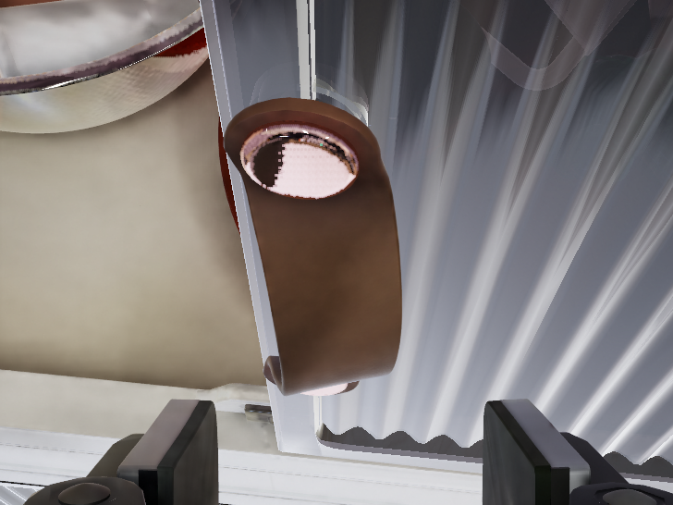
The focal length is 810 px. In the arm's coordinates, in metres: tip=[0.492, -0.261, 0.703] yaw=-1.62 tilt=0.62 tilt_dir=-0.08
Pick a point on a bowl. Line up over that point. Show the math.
Bowl: at (35, 106)
Where the gripper would land: below the image
Offset right in the image ~ -0.104 m
Offset up in the image ~ 0.138 m
Image right, in the arm's axes = (cos(yaw), sin(yaw)) = (cos(-1.62), sin(-1.62)) = (-0.049, -0.999)
Image up, in the arm's axes = (-sin(yaw), cos(yaw)) = (0.999, -0.049)
Move = offset right * image right + offset up * image up = -0.104 * (-0.049, -0.999) + 0.138 * (0.999, -0.049) = (0.143, 0.097) m
Goal = tip + move = (0.492, -0.261) + (0.143, 0.097) = (0.635, -0.164) m
Length of the move = sqrt(0.143**2 + 0.097**2) = 0.173 m
Lined up to begin with (within 0.02 m)? 0.173 >= 0.02, so no
